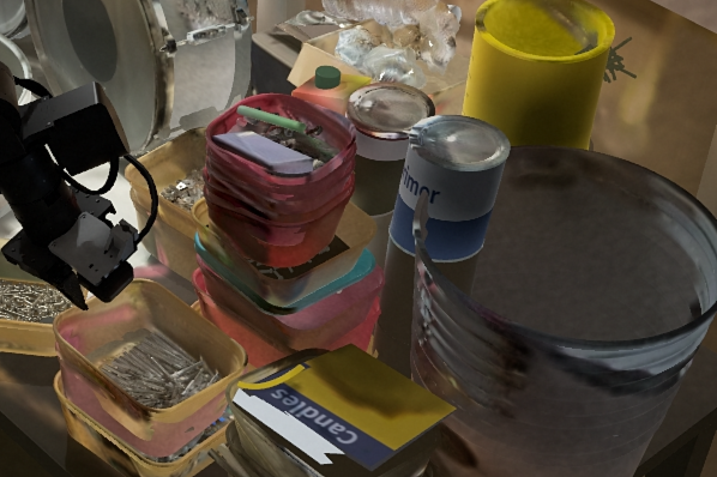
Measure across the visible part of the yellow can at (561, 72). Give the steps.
True size ≈ 16.3 cm
Opposite edges: (470, 60), (613, 80)
Apparent size = √((613 − 470)² + (80 − 60)²) = 144 px
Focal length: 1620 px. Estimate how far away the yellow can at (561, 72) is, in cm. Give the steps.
Depth = focal length × true size / apparent size = 1620 × 16.3 / 144 = 183.4 cm
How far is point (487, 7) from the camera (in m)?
1.79
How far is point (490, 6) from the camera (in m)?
1.80
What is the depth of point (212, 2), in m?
2.04
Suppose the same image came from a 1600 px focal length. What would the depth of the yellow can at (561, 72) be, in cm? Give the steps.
Depth = focal length × true size / apparent size = 1600 × 16.3 / 144 = 181.1 cm
